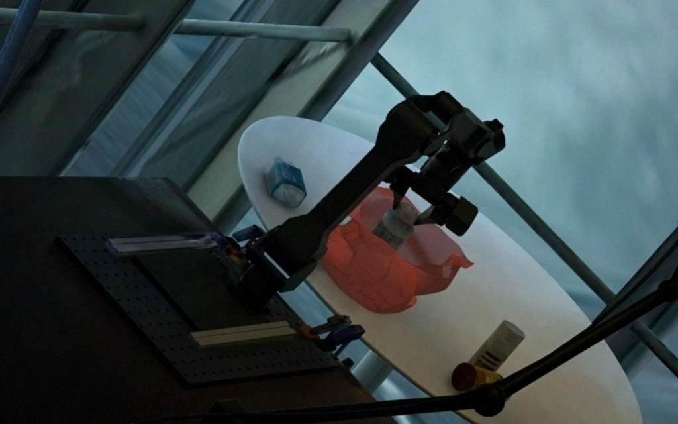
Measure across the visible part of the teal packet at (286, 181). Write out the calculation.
True span ~ 6.6 cm
Opposite edges: (268, 186), (303, 177)
Apparent span = sqrt((303 - 268)**2 + (186 - 177)**2) = 36 px
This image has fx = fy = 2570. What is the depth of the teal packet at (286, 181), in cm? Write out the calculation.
Depth = focal length * true span / apparent span = 2570 * 6.6 / 36 = 471.2 cm
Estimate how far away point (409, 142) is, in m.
3.897
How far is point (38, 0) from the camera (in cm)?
389.2
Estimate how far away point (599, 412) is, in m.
4.615
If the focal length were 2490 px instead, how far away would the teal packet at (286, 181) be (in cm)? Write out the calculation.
Depth = focal length * true span / apparent span = 2490 * 6.6 / 36 = 456.5 cm
